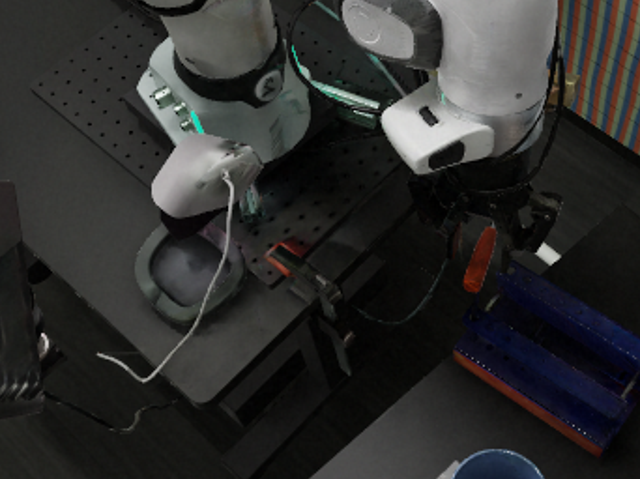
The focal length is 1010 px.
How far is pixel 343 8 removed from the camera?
771 mm

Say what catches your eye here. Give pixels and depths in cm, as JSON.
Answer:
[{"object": "blue metal rack", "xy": [564, 380], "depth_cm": 98.8}]

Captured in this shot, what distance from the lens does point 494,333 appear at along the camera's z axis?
3.360 ft

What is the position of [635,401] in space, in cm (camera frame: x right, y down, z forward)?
(33.7, 17.3, 105.0)

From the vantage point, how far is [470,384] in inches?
42.82

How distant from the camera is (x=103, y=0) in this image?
1435mm

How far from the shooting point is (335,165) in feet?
4.031

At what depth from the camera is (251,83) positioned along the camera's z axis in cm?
108.8

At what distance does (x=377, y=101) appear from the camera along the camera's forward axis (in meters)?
1.238

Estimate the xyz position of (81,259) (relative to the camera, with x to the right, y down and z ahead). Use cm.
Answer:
(-27.7, 2.2, 122.5)

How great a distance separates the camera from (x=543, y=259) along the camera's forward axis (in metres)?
2.218

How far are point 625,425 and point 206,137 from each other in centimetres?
53.3
